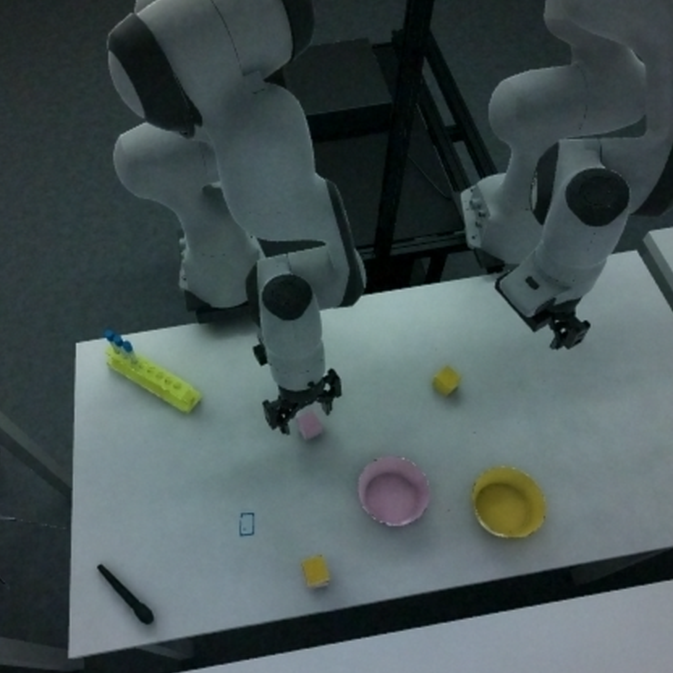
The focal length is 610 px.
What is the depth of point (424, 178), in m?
1.440
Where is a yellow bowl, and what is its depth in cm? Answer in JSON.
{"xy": [494, 494], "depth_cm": 105.0}
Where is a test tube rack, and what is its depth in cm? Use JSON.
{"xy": [170, 384], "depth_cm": 117.0}
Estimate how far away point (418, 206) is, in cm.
140.0
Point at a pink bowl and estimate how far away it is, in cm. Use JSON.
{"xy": [405, 497], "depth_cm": 105.4}
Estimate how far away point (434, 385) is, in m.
1.152
